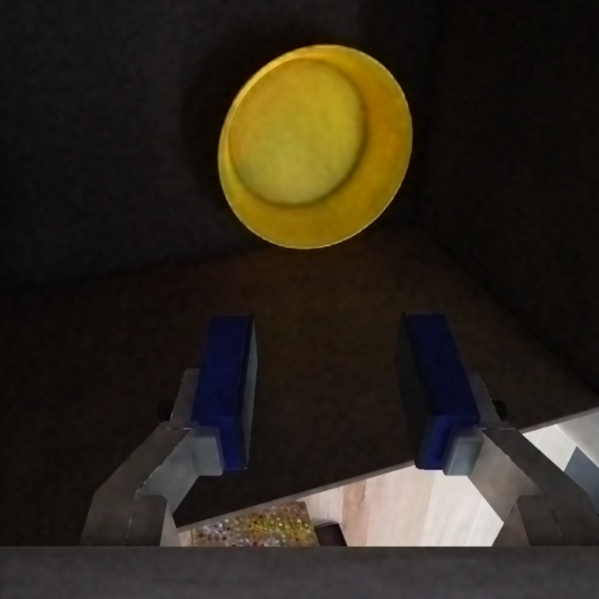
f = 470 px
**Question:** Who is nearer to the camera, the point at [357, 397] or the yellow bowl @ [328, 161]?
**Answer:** the point at [357, 397]

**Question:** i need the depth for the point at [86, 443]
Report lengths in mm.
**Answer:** approximately 213 millimeters

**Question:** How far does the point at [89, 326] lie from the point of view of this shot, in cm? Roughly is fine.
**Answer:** approximately 28 centimeters

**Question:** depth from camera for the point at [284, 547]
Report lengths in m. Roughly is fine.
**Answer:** approximately 0.07 meters

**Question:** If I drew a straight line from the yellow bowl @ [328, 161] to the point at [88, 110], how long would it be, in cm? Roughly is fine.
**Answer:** approximately 15 centimeters

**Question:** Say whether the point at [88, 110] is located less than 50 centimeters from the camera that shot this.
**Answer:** yep

